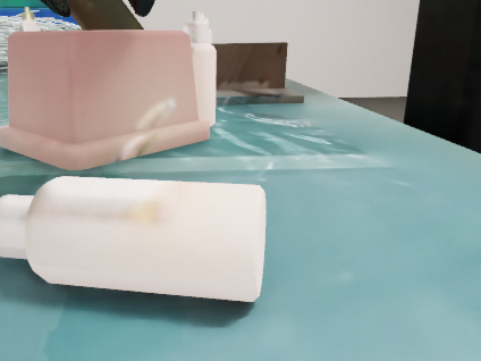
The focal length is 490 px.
length estimate for the pink container (millimetres)	140
the pink container width, estimated (millimetres)	88
the brown angled metal bracket located at x=243, y=85 compared to the pink container, nearer	pink container
